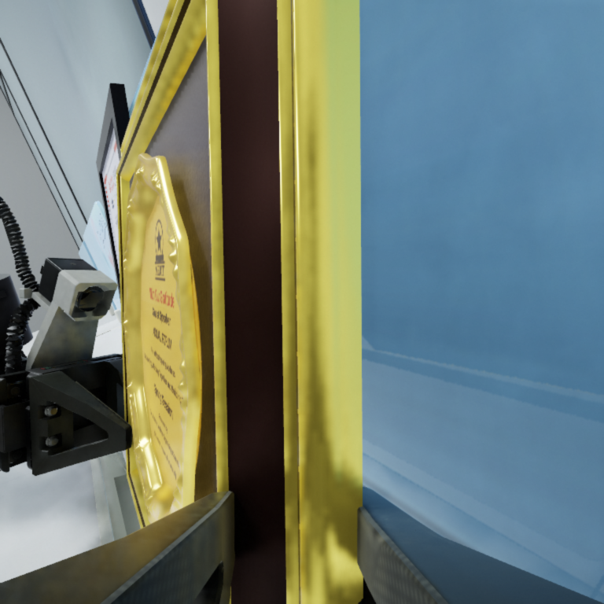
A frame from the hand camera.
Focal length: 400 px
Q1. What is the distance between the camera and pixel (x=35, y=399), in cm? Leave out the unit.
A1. 26.7

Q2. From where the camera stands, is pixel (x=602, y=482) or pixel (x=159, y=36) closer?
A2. pixel (x=602, y=482)

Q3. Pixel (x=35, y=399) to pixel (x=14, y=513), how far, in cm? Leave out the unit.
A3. 22.0

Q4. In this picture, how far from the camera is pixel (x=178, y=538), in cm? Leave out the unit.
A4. 5.2

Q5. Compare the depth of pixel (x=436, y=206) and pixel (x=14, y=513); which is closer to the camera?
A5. pixel (x=436, y=206)

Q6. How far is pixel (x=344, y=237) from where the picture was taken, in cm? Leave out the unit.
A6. 6.5

